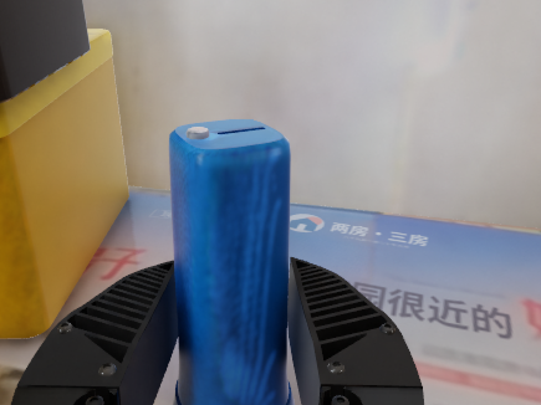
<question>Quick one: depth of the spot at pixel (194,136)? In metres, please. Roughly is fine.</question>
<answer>~0.12 metres</answer>
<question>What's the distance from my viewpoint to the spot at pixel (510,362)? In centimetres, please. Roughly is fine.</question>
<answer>~23 centimetres</answer>
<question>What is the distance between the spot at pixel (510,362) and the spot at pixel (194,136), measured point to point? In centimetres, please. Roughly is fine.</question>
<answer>~19 centimetres</answer>
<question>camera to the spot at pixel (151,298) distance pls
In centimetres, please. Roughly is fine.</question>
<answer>~14 centimetres</answer>
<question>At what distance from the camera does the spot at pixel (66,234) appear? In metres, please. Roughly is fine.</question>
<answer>~0.26 metres</answer>
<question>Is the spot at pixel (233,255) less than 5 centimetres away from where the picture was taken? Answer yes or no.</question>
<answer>no</answer>
